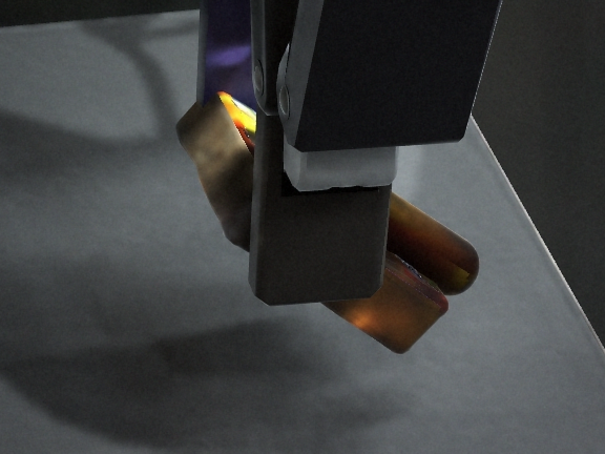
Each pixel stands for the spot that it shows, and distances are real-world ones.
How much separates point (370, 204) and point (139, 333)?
3.12 inches

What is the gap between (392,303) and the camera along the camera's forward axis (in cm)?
48.2

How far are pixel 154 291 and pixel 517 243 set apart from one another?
7.3 cm

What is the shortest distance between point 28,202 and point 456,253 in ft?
0.347

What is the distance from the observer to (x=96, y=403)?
0.504 metres

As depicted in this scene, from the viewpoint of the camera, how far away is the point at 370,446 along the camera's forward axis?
496mm

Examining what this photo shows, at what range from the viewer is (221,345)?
520 mm

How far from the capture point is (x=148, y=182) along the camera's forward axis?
1.857 feet

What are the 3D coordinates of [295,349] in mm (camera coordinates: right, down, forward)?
(-1, 23, 520)

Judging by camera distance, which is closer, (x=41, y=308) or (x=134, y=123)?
(x=41, y=308)

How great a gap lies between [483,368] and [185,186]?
8.2 centimetres

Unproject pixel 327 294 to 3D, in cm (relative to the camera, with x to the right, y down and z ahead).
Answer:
(0.4, 1.1, 46.8)

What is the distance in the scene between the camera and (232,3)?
0.486 meters

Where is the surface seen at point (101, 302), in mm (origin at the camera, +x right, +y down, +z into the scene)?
(-38, 14, 530)

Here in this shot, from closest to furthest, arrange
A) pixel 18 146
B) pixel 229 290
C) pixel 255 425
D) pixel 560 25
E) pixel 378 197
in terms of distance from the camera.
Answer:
pixel 378 197
pixel 255 425
pixel 229 290
pixel 18 146
pixel 560 25

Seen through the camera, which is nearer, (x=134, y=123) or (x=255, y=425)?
(x=255, y=425)

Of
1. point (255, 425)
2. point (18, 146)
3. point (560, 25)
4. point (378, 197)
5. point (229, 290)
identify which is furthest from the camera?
point (560, 25)

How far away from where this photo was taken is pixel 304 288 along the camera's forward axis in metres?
0.466

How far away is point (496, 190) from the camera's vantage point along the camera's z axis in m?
0.568

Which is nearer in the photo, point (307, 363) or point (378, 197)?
point (378, 197)

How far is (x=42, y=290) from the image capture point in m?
0.533

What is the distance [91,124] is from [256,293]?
0.128 meters

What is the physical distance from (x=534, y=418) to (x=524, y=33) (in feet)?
0.557
